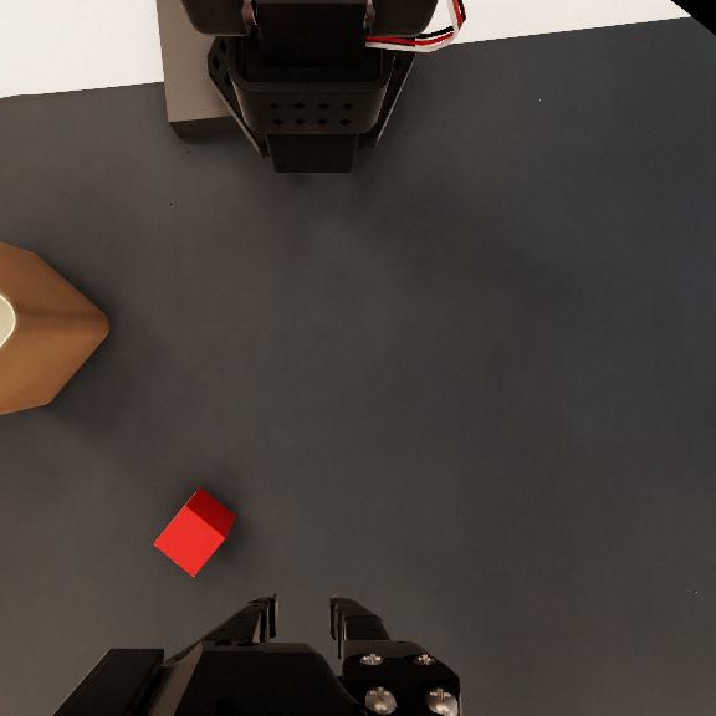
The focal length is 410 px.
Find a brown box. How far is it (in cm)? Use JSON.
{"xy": [56, 320], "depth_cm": 20.6}
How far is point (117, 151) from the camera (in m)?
0.254
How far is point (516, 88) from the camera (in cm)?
24.9
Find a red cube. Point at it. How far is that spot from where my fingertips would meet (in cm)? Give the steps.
Where the fingertips would meet: at (313, 607), depth ≈ 15.0 cm
Red cube: at (198, 540), depth ≈ 23.3 cm
Ahead = object depth − fingertip depth = 23.3 − 15.0 = 8.3 cm
Right of the fingertips ≈ -6.5 cm
Down from the fingertips ≈ 1.2 cm
Straight-line distance = √(ahead² + right² + down²) = √(8.3² + (-6.5)² + 1.2²) = 10.6 cm
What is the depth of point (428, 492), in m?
0.260
